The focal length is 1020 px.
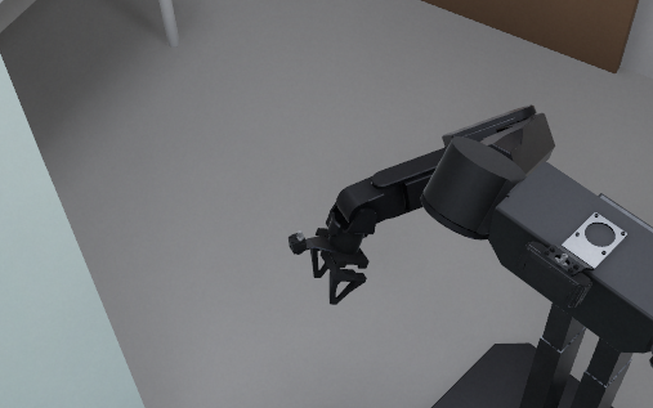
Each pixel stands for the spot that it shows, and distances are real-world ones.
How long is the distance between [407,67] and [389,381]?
1168mm

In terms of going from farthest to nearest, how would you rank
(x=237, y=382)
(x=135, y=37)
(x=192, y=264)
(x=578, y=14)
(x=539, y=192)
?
1. (x=135, y=37)
2. (x=578, y=14)
3. (x=192, y=264)
4. (x=237, y=382)
5. (x=539, y=192)

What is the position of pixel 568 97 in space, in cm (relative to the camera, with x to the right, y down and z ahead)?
(79.3, -35.0, 331.5)

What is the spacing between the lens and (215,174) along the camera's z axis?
3.16 metres

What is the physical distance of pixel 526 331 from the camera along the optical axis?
2802 mm

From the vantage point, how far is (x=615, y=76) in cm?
336.5

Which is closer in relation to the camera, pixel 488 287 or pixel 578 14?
pixel 488 287

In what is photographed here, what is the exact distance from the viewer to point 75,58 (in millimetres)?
3477

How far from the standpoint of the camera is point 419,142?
321.7cm

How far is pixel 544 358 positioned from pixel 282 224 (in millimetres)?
1374

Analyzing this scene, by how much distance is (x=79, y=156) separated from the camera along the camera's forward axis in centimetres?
321.9

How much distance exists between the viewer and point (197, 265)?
2.96 meters

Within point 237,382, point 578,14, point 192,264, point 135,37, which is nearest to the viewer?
point 237,382

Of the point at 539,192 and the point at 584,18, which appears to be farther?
the point at 584,18

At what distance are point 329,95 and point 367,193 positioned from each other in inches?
64.81

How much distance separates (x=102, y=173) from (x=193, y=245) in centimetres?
41.3

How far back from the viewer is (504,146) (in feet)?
5.03

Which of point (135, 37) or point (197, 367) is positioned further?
point (135, 37)

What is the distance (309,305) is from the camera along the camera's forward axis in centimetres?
287.0

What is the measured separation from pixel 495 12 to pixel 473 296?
110.0cm

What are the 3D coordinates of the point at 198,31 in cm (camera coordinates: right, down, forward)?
(-44.3, -60.0, 354.1)

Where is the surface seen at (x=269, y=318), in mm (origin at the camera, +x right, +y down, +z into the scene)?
(-159, 321, 2849)

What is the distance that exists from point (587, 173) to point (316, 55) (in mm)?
993
